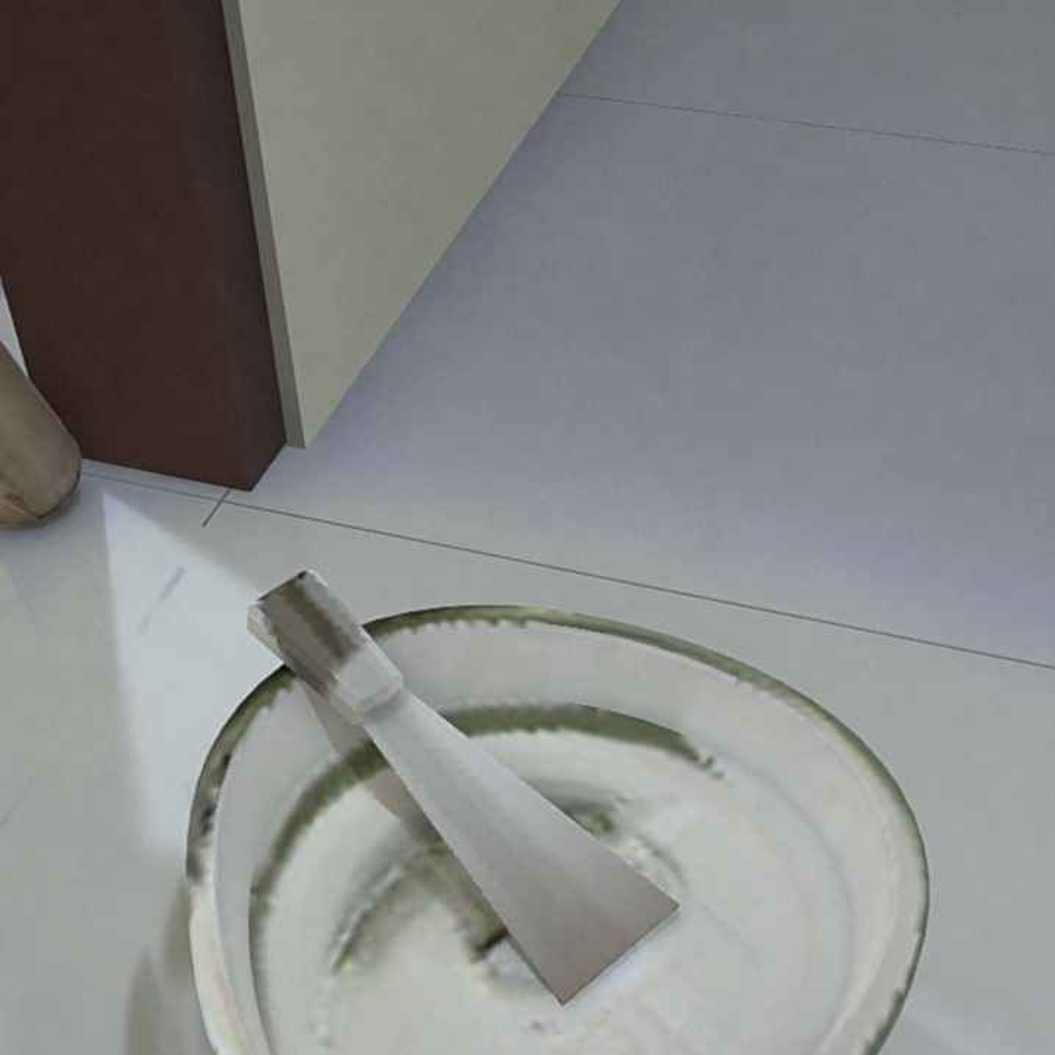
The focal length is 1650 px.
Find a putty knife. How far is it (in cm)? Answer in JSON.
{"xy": [566, 941], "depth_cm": 54.5}
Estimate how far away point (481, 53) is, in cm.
104.5
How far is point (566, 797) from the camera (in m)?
0.597
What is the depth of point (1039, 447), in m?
0.896
